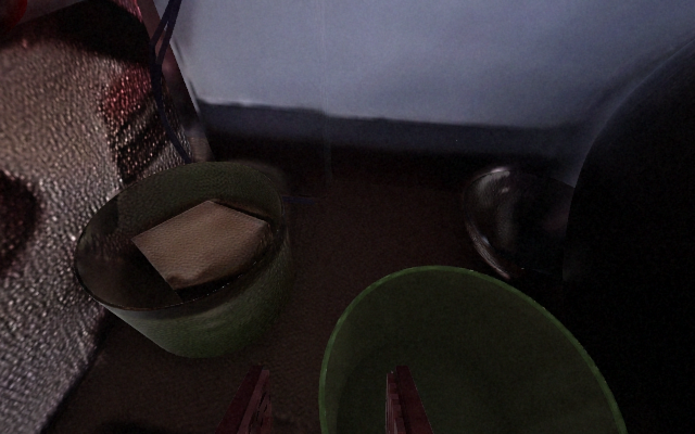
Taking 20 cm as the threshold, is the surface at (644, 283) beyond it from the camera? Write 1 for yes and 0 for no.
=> 0
